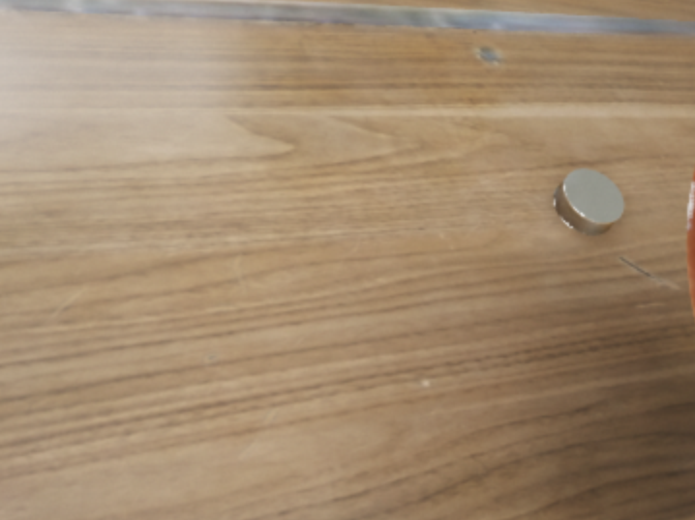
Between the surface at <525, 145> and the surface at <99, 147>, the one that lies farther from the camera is the surface at <525, 145>.
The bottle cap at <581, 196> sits 36.2 cm from the camera.
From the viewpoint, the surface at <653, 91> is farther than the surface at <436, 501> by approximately 17.2 cm.
